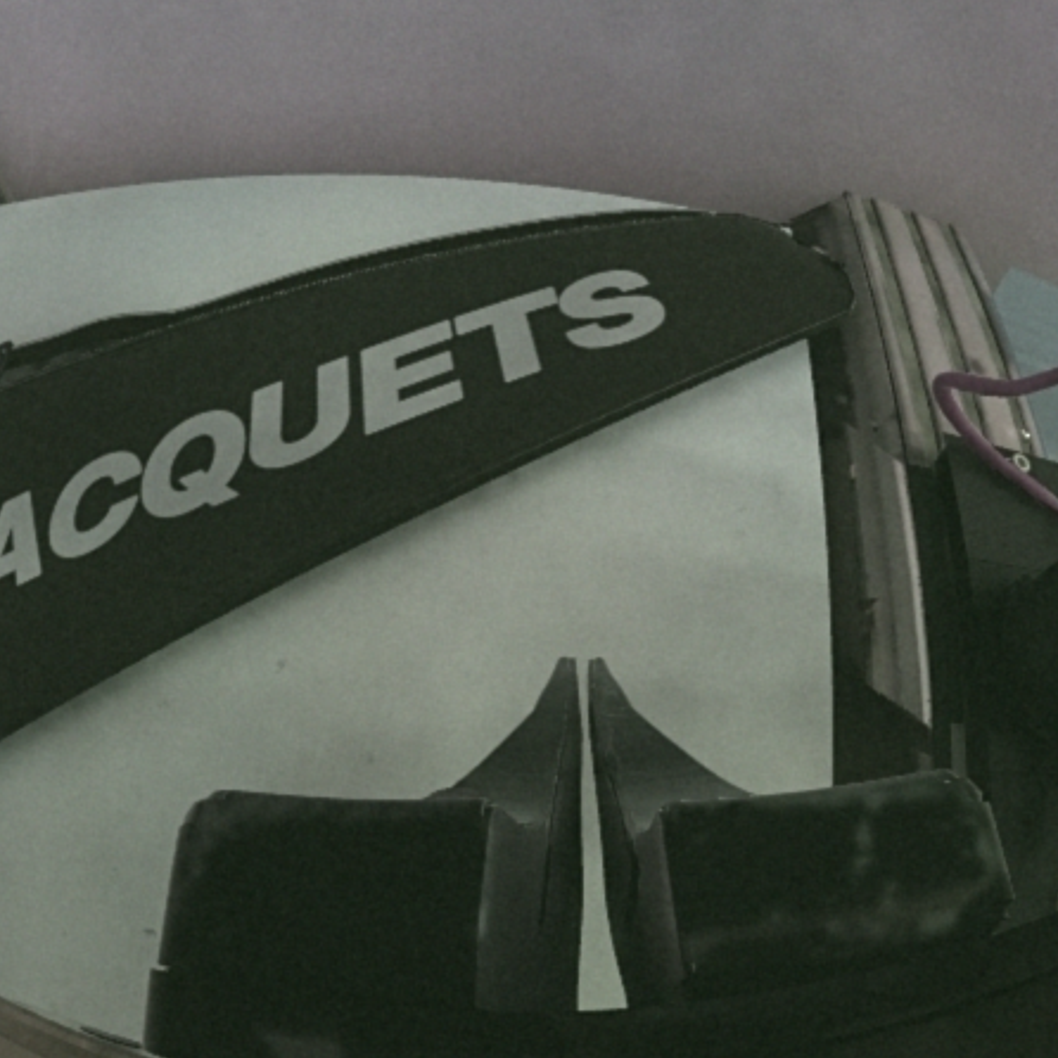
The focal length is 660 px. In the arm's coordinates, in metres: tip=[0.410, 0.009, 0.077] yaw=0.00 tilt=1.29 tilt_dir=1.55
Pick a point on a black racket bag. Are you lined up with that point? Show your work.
Black racket bag: at (281, 442)
Where the gripper would land if it went straight down: (569, 715)
Offset right in the image ≈ -0.109 m
Offset up in the image ≈ 0.100 m
Image right, in the arm's axes = (cos(yaw), sin(yaw)) = (cos(0.00), sin(0.00)) = (1.000, 0.000)
Image up, in the arm's axes = (-sin(yaw), cos(yaw)) = (0.000, 1.000)
Move = offset right × image right + offset up × image up = -0.109 × (1.000, 0.000) + 0.100 × (0.000, 1.000) = (-0.109, 0.100) m
Target = tip + move = (0.410, 0.009) + (-0.109, 0.100) = (0.301, 0.109) m
Length of the move = √((-0.109)² + 0.100²) = 0.148 m
Lined up (within 0.02 m)? 0.148 ≥ 0.02, so no
